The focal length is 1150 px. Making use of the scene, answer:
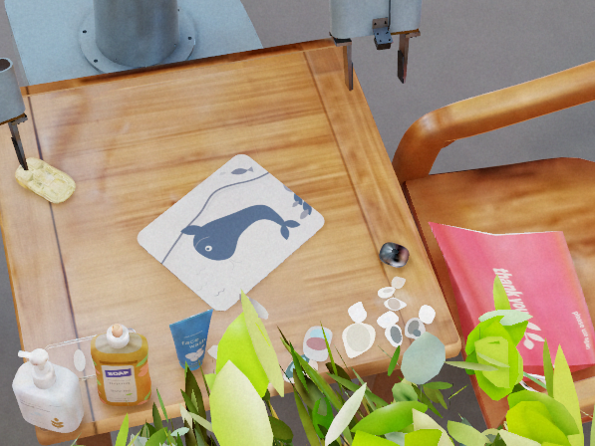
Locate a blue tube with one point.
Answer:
(194,341)

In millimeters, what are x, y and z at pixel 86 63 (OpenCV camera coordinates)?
(-450, -341, 2446)

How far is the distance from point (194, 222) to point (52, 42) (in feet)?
2.355

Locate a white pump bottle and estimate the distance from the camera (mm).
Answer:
(51, 405), 1661 mm

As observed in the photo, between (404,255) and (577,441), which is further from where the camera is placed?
(404,255)

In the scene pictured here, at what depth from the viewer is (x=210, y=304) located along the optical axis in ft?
6.216

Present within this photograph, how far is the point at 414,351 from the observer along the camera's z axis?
1.392 meters

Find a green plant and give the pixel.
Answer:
(231, 412)

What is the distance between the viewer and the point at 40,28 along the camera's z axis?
249.1 cm

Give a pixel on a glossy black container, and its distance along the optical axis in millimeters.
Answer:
(394, 254), 1950 millimeters

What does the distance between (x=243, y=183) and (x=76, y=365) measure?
0.447 metres

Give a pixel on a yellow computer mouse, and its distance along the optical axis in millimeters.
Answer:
(53, 179), 1977 millimeters

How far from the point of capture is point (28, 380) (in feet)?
5.448

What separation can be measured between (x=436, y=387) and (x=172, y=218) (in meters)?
0.678

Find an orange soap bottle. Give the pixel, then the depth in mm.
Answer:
[112,370], 1678 mm

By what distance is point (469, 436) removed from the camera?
1.367 meters

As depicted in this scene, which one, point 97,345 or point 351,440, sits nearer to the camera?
point 351,440

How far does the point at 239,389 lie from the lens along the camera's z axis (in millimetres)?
1158

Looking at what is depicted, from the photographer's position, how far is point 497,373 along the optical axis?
125.4cm

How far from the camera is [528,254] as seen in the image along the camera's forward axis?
212.8cm

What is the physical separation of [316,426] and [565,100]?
999mm

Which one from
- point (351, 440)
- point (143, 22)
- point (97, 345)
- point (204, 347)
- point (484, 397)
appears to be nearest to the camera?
point (351, 440)

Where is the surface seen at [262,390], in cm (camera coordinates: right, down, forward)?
(-3.6, 17.3, 118.2)
